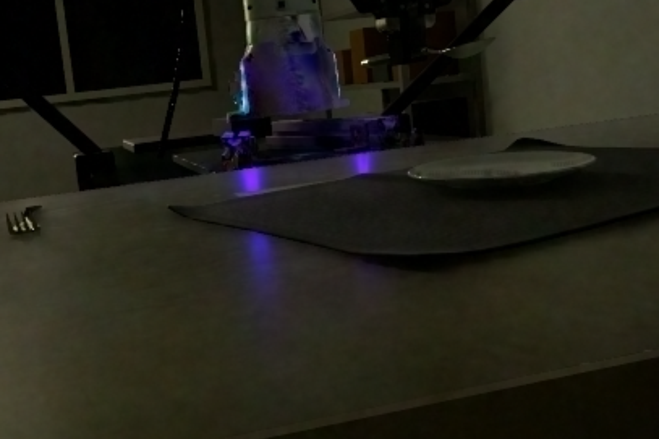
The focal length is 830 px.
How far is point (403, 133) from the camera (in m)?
1.593
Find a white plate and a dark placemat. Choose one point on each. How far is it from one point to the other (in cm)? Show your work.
White plate: pixel (499, 179), depth ≈ 58.6 cm
Dark placemat: pixel (588, 201), depth ≈ 53.7 cm
Gap in the image plane ≈ 4.4 cm
Depth gap = 58.6 − 53.7 = 4.9 cm
Straight-line distance = √(gap in the image plane² + depth gap²) = √(4.4² + 4.9²) = 6.6 cm
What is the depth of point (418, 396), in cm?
26.1
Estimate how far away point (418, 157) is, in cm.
92.4
